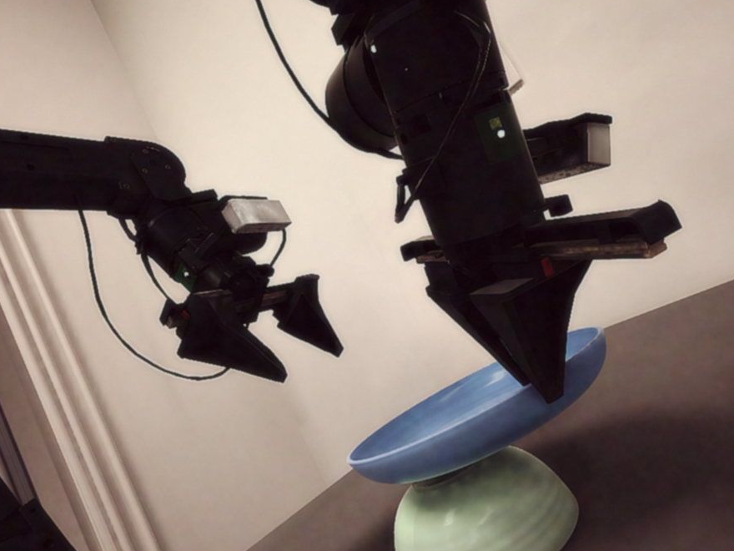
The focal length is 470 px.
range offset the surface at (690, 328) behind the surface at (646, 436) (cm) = 21
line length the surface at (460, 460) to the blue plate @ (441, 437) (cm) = 2
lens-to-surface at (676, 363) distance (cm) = 48
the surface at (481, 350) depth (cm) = 101
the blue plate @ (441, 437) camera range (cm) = 25
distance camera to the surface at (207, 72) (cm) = 140
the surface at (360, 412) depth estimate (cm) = 130
